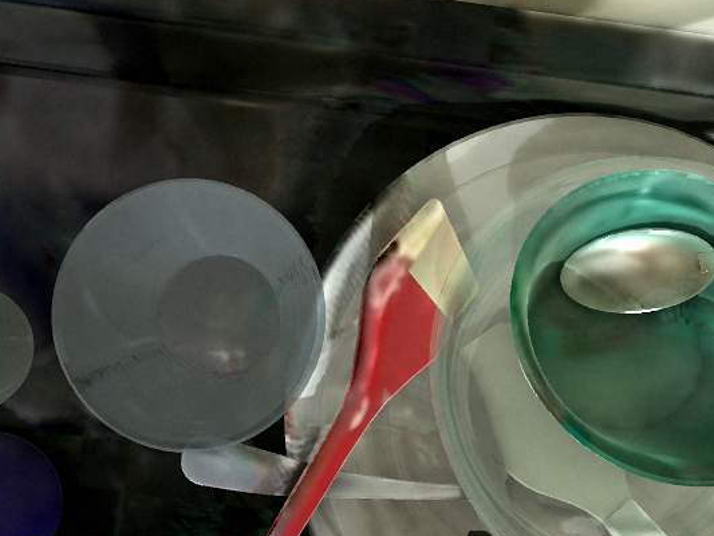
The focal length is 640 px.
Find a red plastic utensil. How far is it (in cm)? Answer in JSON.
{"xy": [402, 339], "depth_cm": 25.6}
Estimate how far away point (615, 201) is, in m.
0.254
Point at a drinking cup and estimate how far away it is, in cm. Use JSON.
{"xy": [197, 287], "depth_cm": 31.9}
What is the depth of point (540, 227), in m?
0.243
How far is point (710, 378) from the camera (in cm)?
26.9
